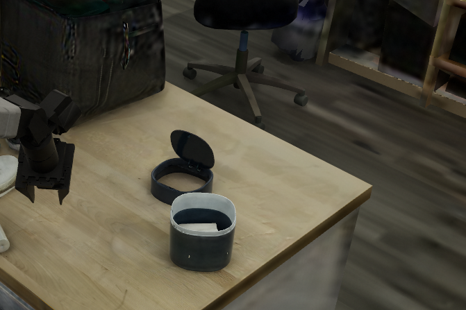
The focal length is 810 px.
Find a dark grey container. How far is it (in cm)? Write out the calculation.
Position in the image: (198, 248)
Endpoints: (168, 244), (232, 250)
Span in the image = sqrt((232 - 168)^2 + (250 - 244)^2) = 64 px
Physical span: about 13.0 cm
Distance = focal length * physical span / span in the image = 810 * 13.0 / 64 = 164.5 cm
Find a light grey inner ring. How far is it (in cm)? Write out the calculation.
Position in the image: (200, 200)
Endpoints: (170, 214), (236, 214)
Span in the image = 236 - 170 = 66 px
Physical span: about 13.6 cm
Distance = focal length * physical span / span in the image = 810 * 13.6 / 66 = 166.9 cm
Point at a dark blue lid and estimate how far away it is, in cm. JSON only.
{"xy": [192, 153], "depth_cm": 185.2}
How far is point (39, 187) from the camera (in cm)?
152.9
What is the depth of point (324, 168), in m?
1.980
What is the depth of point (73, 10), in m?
1.938
